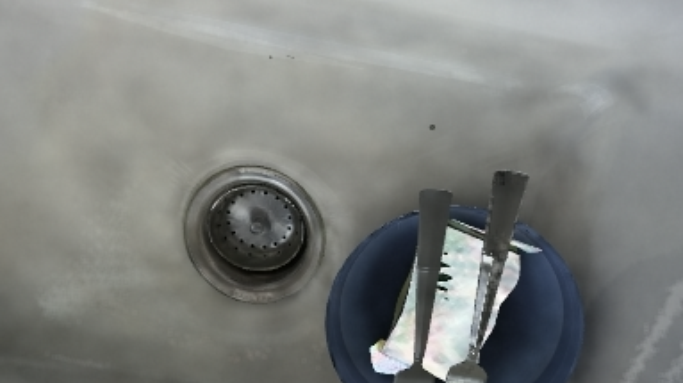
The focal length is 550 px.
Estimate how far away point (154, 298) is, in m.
0.451
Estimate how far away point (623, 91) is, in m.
0.356
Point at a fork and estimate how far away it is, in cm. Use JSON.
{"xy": [468, 380], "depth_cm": 38.1}
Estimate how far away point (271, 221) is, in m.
0.466
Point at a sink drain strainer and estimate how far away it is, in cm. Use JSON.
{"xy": [236, 227], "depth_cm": 46.9}
